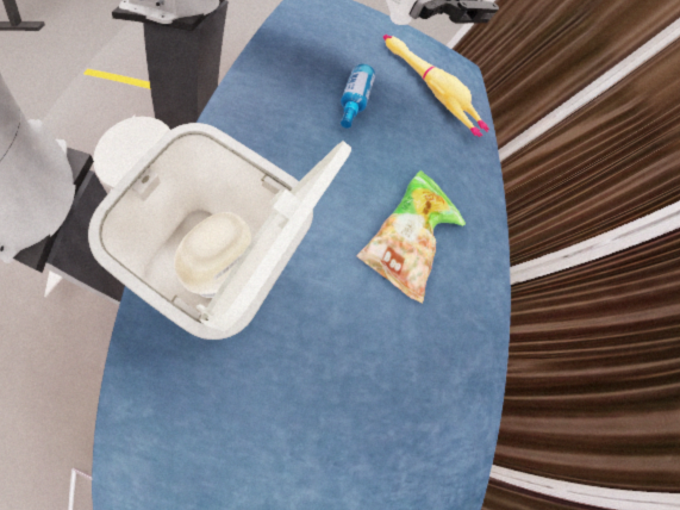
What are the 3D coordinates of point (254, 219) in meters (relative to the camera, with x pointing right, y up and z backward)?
(-0.094, 0.038, -0.332)

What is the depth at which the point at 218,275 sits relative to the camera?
0.236 meters

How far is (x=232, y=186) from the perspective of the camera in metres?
0.293

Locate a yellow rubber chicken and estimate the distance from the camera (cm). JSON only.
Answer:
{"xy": [442, 88], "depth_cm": 58.0}

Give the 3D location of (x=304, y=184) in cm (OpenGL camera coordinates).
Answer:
(-2.6, 5.1, -22.3)

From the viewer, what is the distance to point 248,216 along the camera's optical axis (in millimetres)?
331

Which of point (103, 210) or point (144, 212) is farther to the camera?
point (144, 212)

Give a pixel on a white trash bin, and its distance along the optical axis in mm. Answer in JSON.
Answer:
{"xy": [135, 209], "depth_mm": 231}

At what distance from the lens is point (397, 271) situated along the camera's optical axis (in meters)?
0.439

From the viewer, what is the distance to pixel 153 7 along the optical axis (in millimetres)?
405

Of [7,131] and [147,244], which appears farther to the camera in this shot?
[147,244]

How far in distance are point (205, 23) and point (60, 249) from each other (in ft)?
1.644

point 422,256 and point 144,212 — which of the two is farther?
point 422,256

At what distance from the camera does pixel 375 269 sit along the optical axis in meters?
0.432

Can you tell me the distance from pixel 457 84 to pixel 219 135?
0.558 meters

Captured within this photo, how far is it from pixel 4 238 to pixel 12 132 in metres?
0.138

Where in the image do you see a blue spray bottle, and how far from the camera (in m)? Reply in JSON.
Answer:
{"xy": [361, 72], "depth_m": 0.497}

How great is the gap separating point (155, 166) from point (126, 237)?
74 mm

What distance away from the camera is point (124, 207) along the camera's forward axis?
0.213 meters

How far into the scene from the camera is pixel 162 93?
0.630 m
